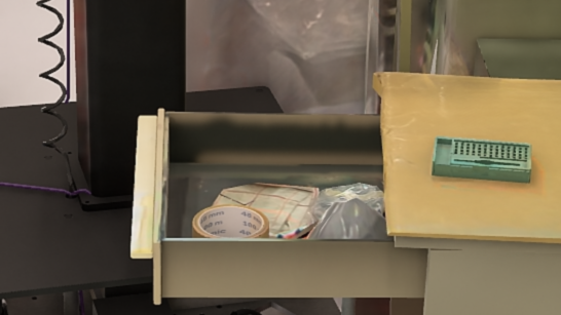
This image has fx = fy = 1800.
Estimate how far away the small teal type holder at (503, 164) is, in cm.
216.4
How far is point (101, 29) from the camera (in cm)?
248.4
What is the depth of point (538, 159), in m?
2.204
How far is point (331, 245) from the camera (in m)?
2.091
